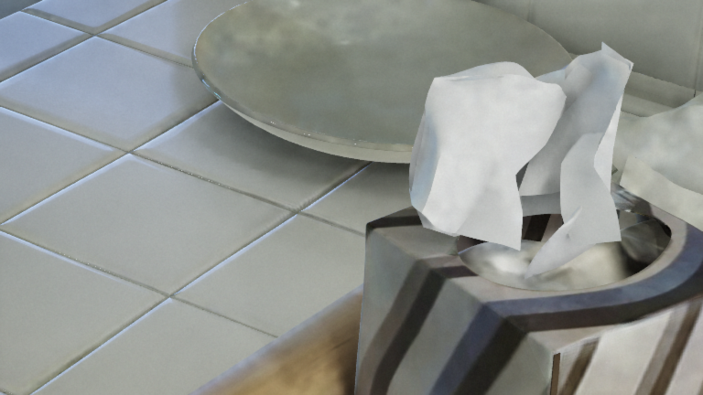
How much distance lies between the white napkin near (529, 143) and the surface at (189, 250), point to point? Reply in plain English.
Around 30.0 cm.
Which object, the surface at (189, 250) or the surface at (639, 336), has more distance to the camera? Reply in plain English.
The surface at (189, 250) is further.
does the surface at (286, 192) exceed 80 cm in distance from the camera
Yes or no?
yes
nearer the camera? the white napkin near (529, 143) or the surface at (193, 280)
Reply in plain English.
Going with the white napkin near (529, 143).
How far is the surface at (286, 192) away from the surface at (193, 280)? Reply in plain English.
Around 10.3 cm.
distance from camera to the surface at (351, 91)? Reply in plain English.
Roughly 120.9 cm.
